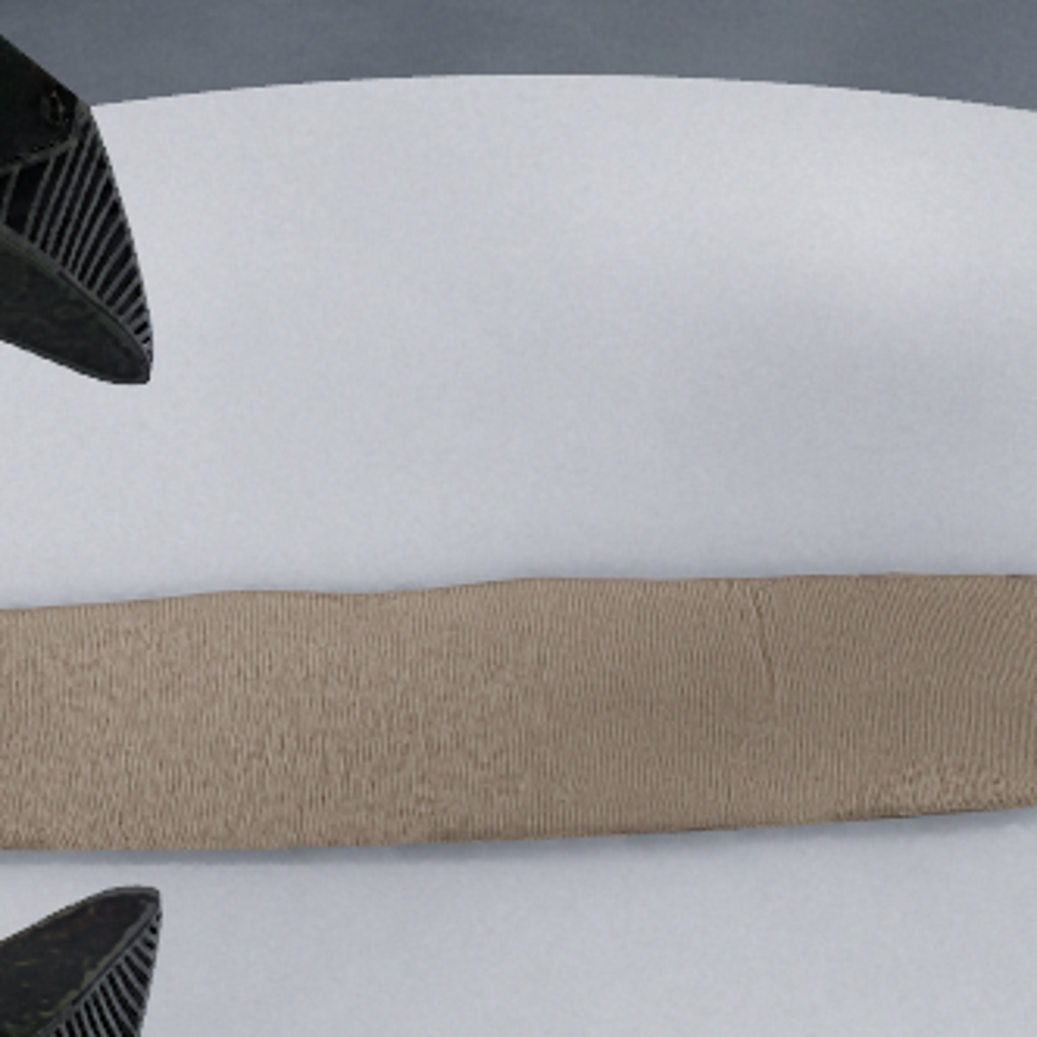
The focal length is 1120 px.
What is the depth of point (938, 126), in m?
0.46
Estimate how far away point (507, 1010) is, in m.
0.34
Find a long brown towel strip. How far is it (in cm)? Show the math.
Location: (776, 726)
Edge pixels: (679, 578), (690, 830)
Span in the image = √((690 − 679)² + (830 − 578)²) = 252 px
True span ≈ 8.3 cm
Distance = focal length × true span ÷ span in the image = 1120 × 8.3 ÷ 252 = 36.9 cm
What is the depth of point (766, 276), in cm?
42.2
